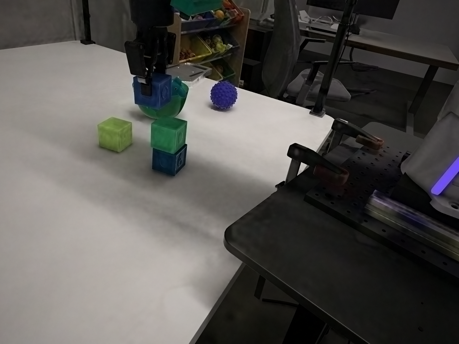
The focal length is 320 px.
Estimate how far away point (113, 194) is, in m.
0.591
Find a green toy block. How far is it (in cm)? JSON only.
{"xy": [165, 135], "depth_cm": 62.2}
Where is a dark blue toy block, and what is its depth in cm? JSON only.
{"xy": [161, 162], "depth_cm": 65.9}
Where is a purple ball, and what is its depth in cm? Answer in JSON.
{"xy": [222, 95], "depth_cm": 95.9}
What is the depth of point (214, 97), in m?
0.973
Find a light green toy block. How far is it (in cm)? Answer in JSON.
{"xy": [114, 133], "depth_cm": 69.2}
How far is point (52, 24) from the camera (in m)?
1.341
